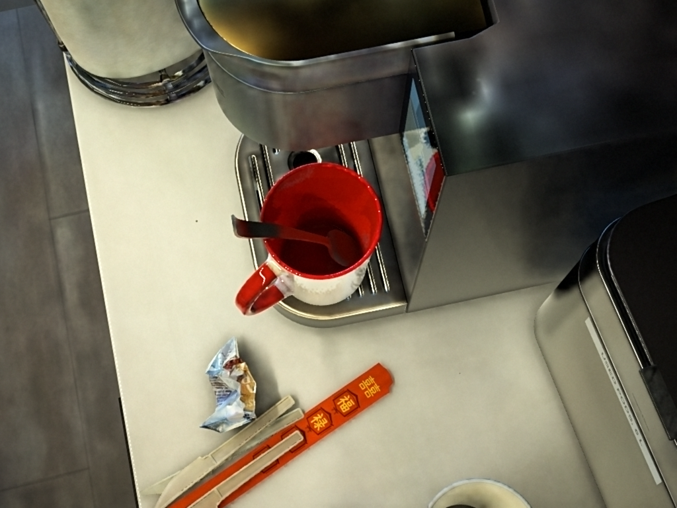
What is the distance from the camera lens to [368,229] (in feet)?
2.436

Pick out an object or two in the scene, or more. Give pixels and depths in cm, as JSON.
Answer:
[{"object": "spoon", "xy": [341, 242], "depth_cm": 78.5}, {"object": "plastic knife", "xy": [250, 469], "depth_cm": 78.7}, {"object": "crumpled snack wrapper", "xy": [235, 405], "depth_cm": 77.7}, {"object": "paper towel holder", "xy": [82, 73], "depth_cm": 87.8}]

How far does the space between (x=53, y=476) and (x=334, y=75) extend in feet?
4.200

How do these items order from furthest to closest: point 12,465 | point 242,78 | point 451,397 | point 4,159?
1. point 4,159
2. point 12,465
3. point 451,397
4. point 242,78

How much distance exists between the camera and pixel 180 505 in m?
0.784

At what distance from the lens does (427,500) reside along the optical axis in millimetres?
788

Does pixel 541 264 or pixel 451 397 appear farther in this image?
pixel 451 397

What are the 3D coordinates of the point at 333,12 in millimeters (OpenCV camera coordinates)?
(-3, -138, 547)

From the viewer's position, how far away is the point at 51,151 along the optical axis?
181.0 cm

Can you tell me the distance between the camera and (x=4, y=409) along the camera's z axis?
167.0cm

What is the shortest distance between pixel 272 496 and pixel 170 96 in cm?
37.3

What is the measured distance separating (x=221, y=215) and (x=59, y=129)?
3.520 ft

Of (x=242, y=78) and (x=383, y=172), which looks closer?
(x=242, y=78)

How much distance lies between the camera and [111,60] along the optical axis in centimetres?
81.2

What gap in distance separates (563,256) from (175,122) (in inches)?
14.84

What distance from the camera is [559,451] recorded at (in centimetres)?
79.9

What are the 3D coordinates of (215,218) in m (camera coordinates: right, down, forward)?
(-0.111, -0.032, 0.859)

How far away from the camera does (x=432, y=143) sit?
1.760ft
